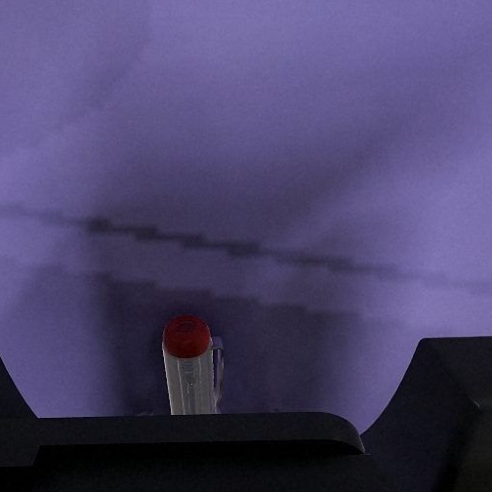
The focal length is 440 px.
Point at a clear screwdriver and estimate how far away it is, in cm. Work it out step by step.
Position in the image: (190, 389)
Edge pixels: (164, 365), (223, 365)
Apparent size = 223 − 164 = 59 px
Actual size ≈ 1.8 cm
Distance = focal length × actual size / apparent size = 440 × 1.8 / 59 = 13.4 cm
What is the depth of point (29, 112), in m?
0.108
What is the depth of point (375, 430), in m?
0.066
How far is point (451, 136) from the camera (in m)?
0.112
